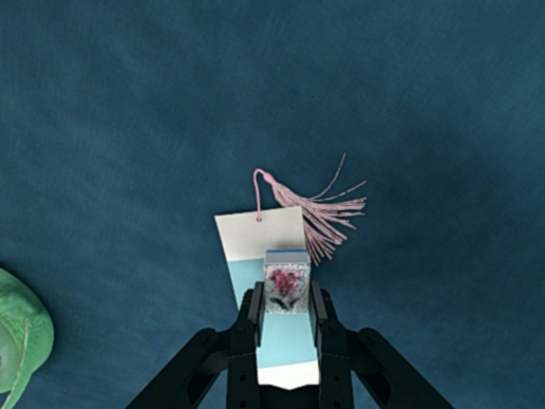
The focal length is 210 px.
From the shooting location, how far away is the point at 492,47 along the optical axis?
13.4cm

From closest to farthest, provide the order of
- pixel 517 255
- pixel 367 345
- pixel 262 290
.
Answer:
1. pixel 367 345
2. pixel 262 290
3. pixel 517 255

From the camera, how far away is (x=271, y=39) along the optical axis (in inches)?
5.60

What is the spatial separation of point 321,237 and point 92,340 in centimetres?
25.6

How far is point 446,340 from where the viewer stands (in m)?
0.197

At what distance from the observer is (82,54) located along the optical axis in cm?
15.2

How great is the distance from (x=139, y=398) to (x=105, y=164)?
15.6cm

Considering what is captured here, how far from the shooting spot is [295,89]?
0.148m

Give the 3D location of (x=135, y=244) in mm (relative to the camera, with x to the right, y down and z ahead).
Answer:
(-115, 36, 187)

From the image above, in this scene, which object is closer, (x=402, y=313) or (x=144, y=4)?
(x=144, y=4)

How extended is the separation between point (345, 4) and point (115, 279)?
27.4cm

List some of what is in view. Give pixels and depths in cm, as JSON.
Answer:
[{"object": "small floral block", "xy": [278, 266], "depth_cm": 14.3}, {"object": "tasseled blue card", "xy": [246, 240], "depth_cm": 17.6}]

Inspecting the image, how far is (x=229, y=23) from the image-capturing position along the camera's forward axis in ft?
0.465

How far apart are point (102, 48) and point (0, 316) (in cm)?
22.7

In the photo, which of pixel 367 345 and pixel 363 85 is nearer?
pixel 367 345

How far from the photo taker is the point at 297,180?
16.4 cm

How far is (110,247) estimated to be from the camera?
189 mm

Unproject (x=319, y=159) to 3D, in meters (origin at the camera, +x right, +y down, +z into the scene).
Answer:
(0.037, -0.033, 0.159)
